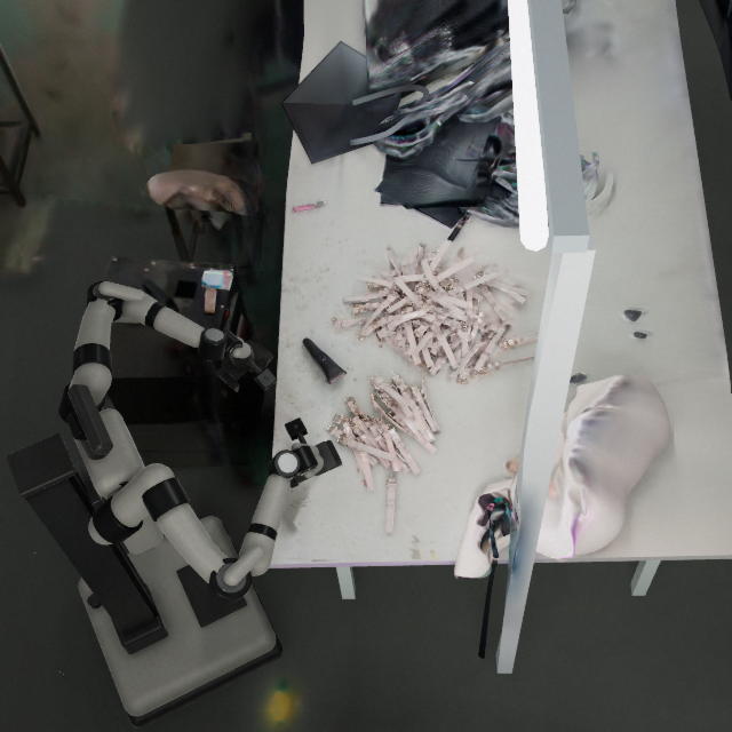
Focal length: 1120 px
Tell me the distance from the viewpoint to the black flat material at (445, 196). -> 11.1 feet
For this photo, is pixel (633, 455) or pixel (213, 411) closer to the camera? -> Pixel (633, 455)
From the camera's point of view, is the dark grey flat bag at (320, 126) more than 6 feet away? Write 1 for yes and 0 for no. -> 1
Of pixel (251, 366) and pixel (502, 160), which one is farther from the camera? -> Pixel (502, 160)
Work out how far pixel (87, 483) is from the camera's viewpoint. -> 8.5 feet
